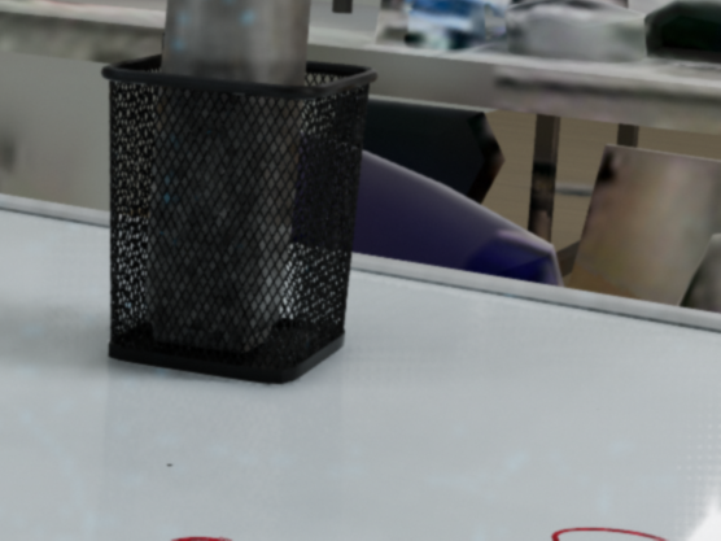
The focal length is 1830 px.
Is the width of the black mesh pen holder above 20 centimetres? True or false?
False

